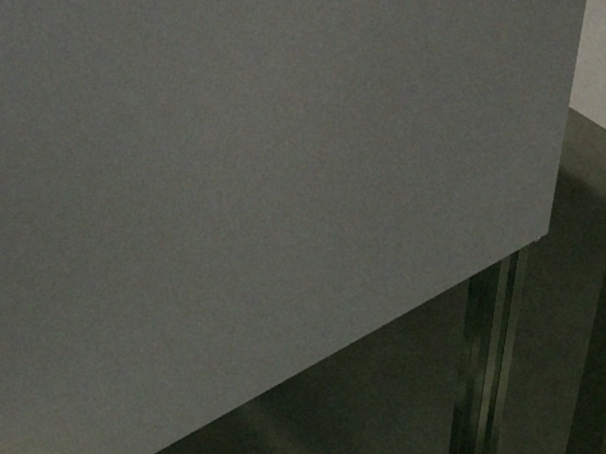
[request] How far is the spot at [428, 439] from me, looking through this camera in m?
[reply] 1.67
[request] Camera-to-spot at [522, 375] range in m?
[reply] 1.76
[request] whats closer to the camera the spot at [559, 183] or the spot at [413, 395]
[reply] spot at [413, 395]
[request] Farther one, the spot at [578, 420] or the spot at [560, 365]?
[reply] spot at [560, 365]
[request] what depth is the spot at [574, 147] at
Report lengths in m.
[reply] 2.17
